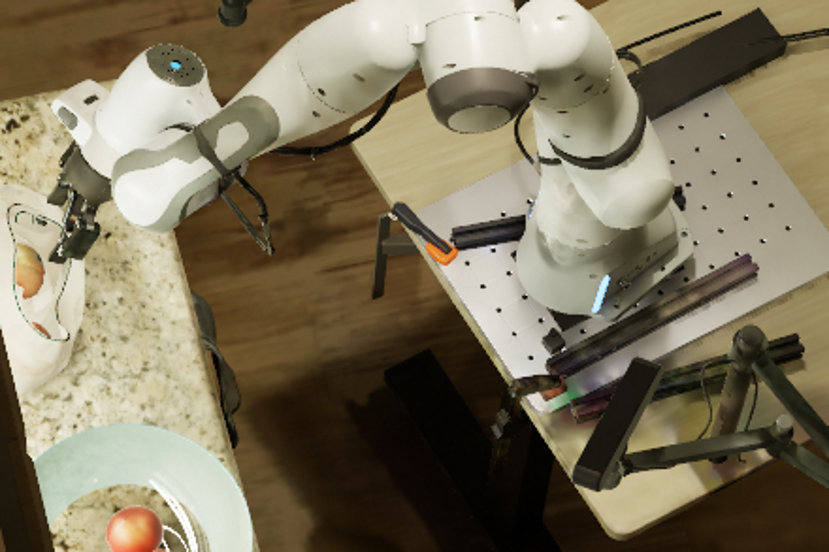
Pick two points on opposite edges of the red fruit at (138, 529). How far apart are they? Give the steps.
True span ≈ 6.7 cm
Opposite edges: (109, 544), (159, 519)
Apparent span = √((159 - 109)² + (544 - 519)²) = 56 px
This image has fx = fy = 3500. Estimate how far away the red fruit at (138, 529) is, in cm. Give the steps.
Depth = focal length × true span / apparent span = 3500 × 6.7 / 56 = 418.8 cm
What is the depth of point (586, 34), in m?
3.794
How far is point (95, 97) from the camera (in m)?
4.102
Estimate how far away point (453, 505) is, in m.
5.213
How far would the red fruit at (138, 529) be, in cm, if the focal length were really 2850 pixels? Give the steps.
Depth = focal length × true span / apparent span = 2850 × 6.7 / 56 = 341.0 cm
